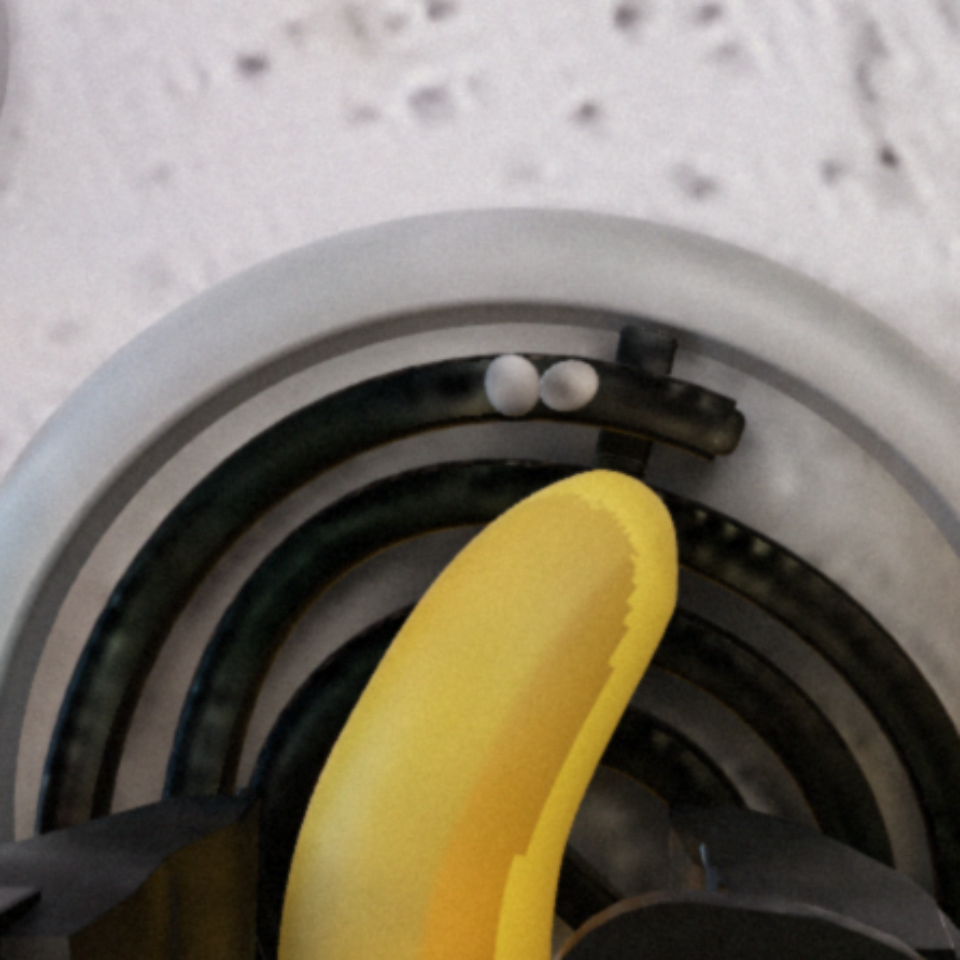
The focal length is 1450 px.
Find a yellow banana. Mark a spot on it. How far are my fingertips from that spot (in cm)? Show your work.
Where the fingertips would meet: at (465, 926), depth ≈ 14.1 cm
Yellow banana: at (481, 659), depth ≈ 12.3 cm
Forward = object depth − fingertip depth = 12.3 − 14.1 = -1.8 cm
Right of the fingertips ≈ 0.3 cm
Down from the fingertips ≈ -2.7 cm
Distance = √(forward² + right² + down²) = √((-1.8)² + 0.3² + (-2.7)²) = 3.3 cm
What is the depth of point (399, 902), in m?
0.121
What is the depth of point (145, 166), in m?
0.161
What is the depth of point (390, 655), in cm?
12.8
